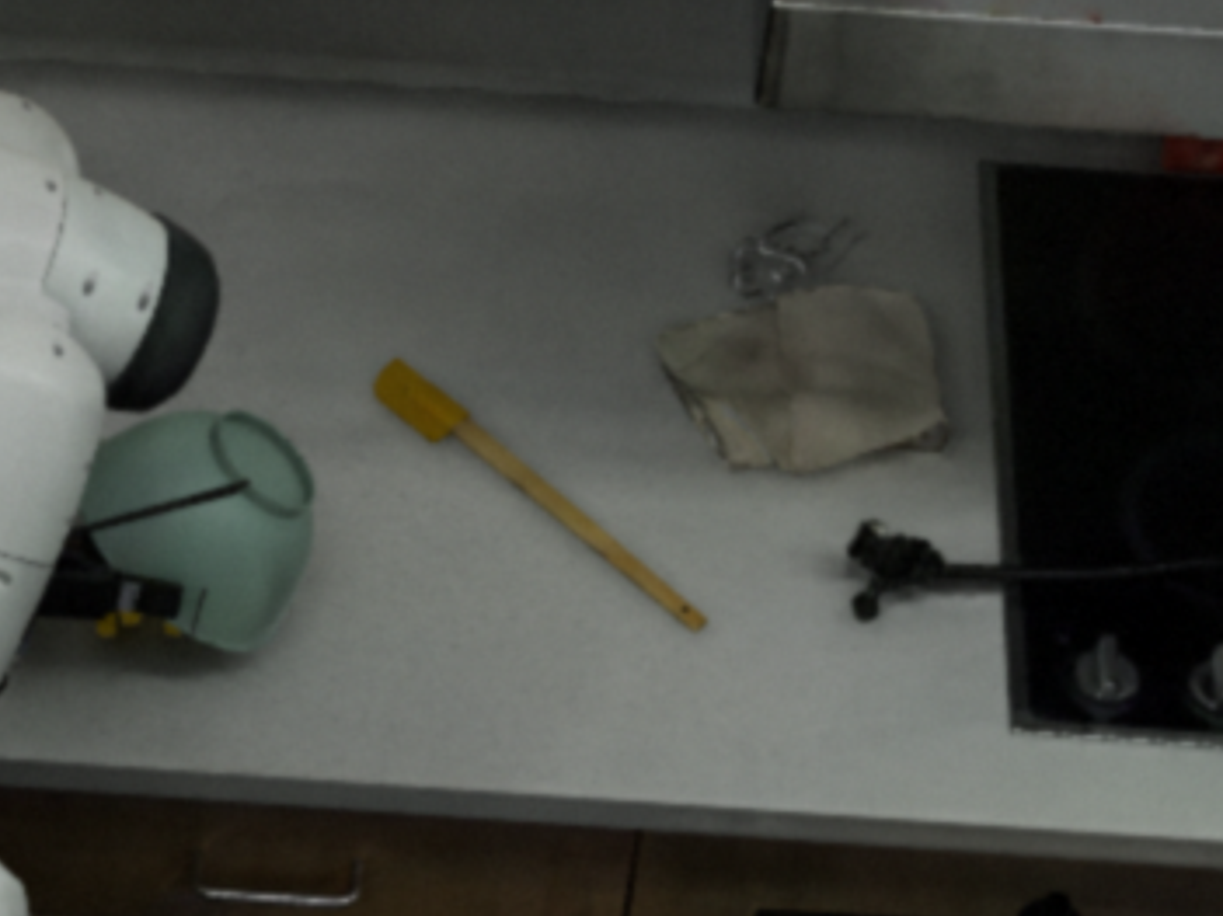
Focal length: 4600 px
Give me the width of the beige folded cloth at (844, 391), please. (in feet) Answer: 0.6
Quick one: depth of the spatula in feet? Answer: 9.9
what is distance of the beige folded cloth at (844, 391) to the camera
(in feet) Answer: 9.9
